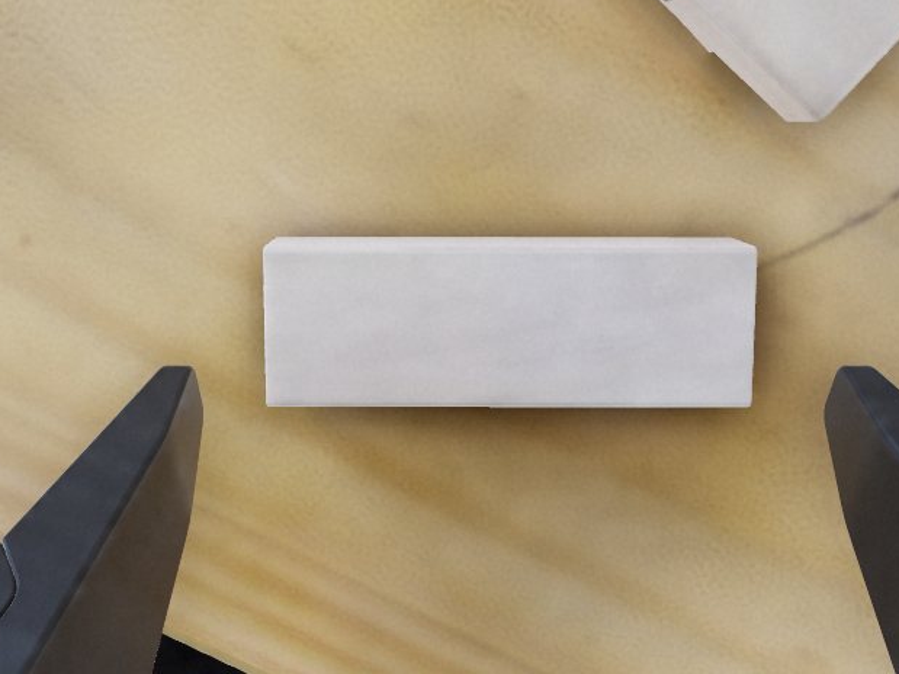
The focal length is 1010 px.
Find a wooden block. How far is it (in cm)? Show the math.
Location: (571, 314)
Opposite edges: (264, 321), (754, 321)
Apparent span = 754 - 264 = 490 px
True span ≈ 7.5 cm
Depth = focal length * true span / apparent span = 1010 * 7.5 / 490 = 15.5 cm
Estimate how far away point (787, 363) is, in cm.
17.1
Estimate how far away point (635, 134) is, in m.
0.17
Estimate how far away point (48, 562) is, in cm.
10.3
